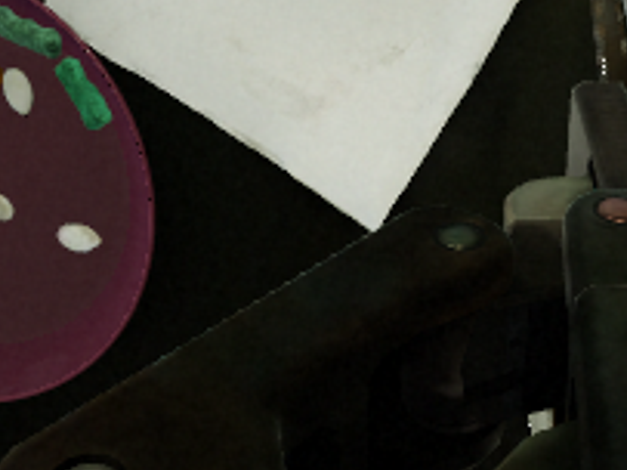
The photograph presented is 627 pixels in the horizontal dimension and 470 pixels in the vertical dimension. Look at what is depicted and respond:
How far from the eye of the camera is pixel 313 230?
18.06 inches

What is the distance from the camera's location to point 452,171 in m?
0.433

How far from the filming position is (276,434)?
0.313 feet

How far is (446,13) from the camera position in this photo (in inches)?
16.15

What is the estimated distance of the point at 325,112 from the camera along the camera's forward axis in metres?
0.429

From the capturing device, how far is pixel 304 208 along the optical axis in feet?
1.500

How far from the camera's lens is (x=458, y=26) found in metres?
0.405

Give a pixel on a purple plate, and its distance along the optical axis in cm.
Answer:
(29, 335), 51.2 cm
